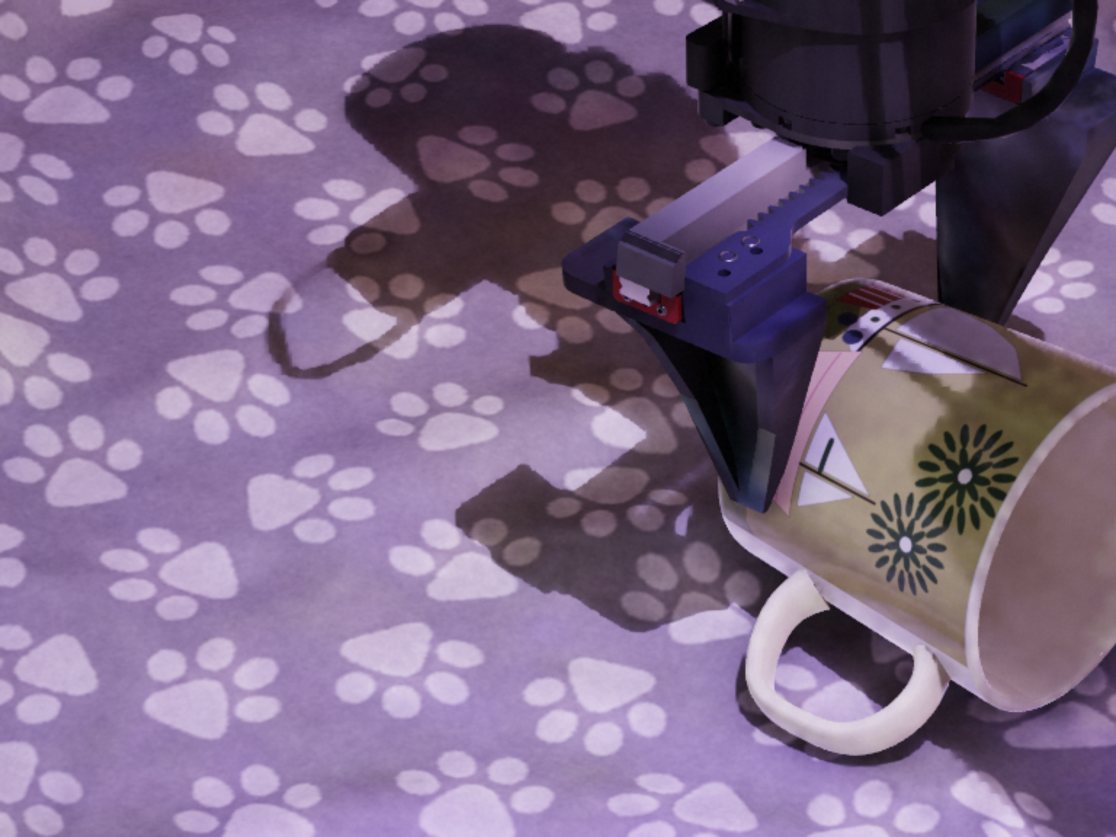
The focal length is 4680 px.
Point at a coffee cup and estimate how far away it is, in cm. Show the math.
Location: (1016, 548)
Edge pixels: (852, 755), (1011, 329)
Span in the image = √((1011 - 852)² + (755 - 329)²) = 455 px
Real span ≈ 11.2 cm
Depth = focal length · real span / span in the image = 4680 · 11.2 / 455 = 115.2 cm
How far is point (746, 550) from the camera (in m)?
1.205
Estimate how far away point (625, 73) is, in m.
1.377
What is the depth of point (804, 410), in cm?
114.9
